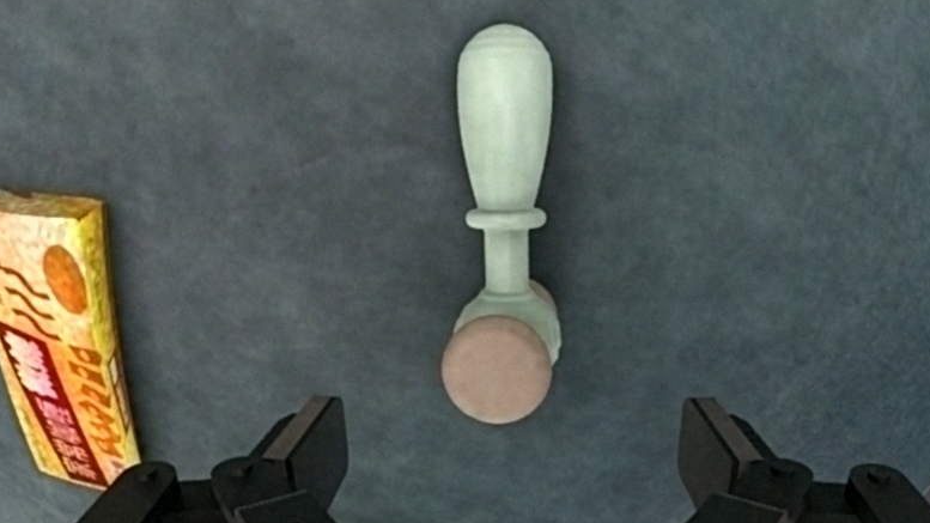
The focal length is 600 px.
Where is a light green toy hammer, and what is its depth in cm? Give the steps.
Pixel: (506, 317)
Endpoints: (497, 423), (519, 26)
Size in pixels = √((519 − 497)² + (423 − 26)²) = 398 px
True size ≈ 12.4 cm
Depth = focal length × true size ÷ size in pixels = 600 × 12.4 ÷ 398 = 18.7 cm
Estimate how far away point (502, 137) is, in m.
0.18
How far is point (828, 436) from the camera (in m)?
0.29
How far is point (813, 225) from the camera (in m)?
0.24
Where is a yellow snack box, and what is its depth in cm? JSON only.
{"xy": [54, 346], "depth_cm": 21.3}
